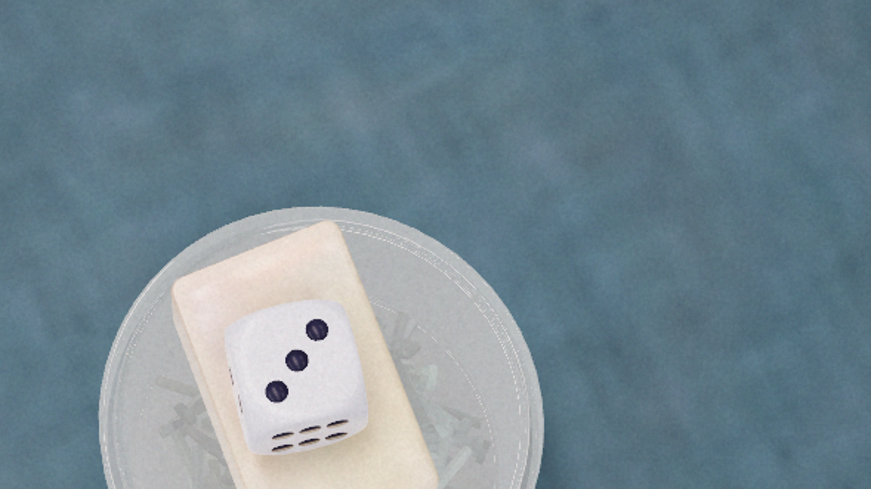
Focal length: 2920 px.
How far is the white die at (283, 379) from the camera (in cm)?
40.4
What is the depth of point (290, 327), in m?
0.395
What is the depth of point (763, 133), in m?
0.473
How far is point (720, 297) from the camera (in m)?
0.463
